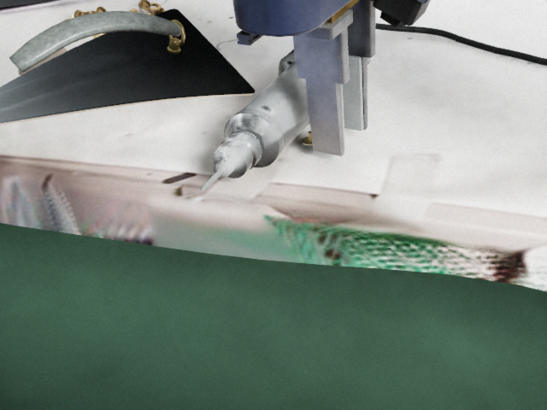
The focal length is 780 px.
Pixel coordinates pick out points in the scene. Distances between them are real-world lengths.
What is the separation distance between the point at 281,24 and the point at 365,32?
0.10 meters

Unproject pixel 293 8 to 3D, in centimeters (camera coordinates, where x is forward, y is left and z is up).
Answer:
(35.7, -0.9, 9.0)

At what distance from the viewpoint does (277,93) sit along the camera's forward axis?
18.82 inches

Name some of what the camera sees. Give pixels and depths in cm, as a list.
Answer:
- gold ring fitting [174,42]: 56.9 cm
- black leather panel [99,64]: 55.6 cm
- grey electric screwdriver [261,137]: 45.0 cm

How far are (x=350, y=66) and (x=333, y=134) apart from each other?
0.04 m

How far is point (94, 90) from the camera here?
51.7 centimetres

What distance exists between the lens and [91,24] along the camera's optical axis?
518 mm

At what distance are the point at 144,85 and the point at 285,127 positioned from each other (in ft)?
0.40

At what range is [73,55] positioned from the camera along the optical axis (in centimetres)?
57.2

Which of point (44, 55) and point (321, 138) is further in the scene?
point (44, 55)

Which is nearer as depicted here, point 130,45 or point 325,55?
point 325,55

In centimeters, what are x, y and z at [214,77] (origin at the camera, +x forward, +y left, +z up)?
(56.5, 4.3, 9.3)

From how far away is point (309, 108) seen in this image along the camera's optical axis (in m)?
0.45

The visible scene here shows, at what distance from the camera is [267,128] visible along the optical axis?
451mm

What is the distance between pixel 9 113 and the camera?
48.2cm

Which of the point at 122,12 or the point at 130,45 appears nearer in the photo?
the point at 122,12

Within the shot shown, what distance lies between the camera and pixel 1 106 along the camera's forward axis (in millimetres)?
509

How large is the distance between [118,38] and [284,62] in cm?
13.8
